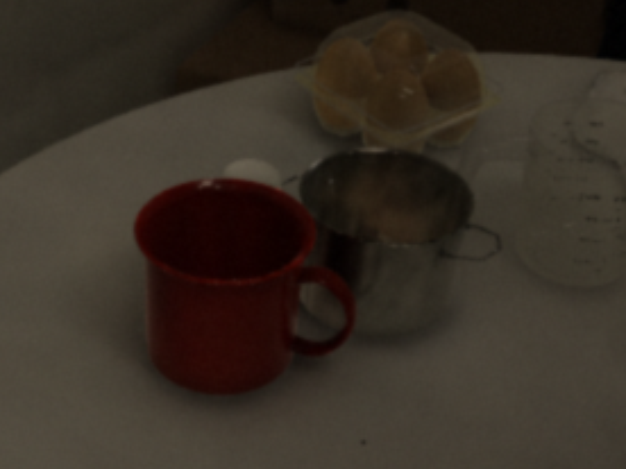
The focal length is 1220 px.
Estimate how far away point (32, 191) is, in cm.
77.5
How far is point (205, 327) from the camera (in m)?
0.602
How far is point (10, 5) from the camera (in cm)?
104.6
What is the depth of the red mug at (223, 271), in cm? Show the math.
True size ≈ 11.3 cm
Opposite edges: (179, 186), (278, 377)
Apparent size = sqrt((278 - 179)^2 + (377 - 186)^2) = 215 px
Distance = focal length * true size / apparent size = 1220 * 11.3 / 215 = 64.1 cm
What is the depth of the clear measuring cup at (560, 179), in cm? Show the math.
True size ≈ 10.4 cm
Opposite edges: (521, 258), (602, 97)
Apparent size = sqrt((602 - 521)^2 + (258 - 97)^2) = 180 px
Distance = focal length * true size / apparent size = 1220 * 10.4 / 180 = 70.5 cm
